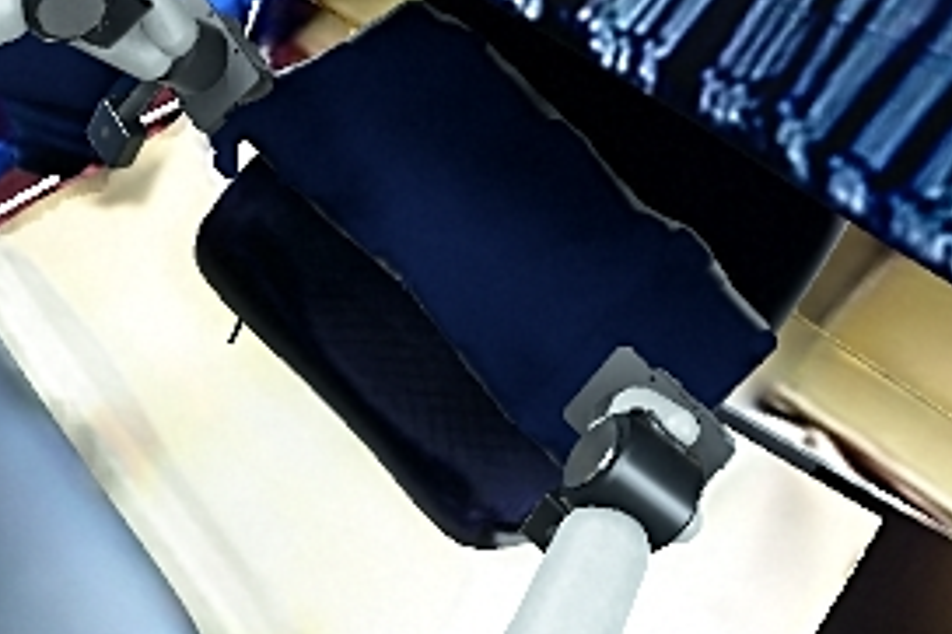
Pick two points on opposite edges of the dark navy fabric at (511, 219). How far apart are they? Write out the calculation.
Actual span ≈ 19.0 cm
Endpoints: (430, 314), (584, 135)
Apparent span = √((584 - 430)² + (314 - 135)²) = 236 px
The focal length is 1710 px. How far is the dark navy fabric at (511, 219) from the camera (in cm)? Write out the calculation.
Depth = focal length × actual span / apparent span = 1710 × 19.0 / 236 = 137.7 cm
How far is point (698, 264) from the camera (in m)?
1.319
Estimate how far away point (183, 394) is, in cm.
139.1
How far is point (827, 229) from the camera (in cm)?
134.8
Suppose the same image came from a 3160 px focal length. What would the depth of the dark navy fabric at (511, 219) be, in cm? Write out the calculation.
Depth = focal length × actual span / apparent span = 3160 × 19.0 / 236 = 254.4 cm
